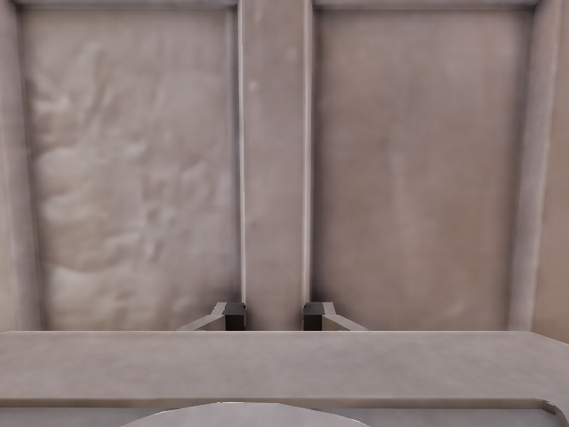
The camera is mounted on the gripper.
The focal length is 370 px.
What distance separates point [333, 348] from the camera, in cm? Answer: The camera is 11.7 cm from point [333, 348].
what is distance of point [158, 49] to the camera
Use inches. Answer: Estimated at 6.7 in.
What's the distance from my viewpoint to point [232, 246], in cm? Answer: About 18.2 cm from the camera.
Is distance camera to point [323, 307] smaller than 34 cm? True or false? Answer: true
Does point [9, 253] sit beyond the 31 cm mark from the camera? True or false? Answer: false
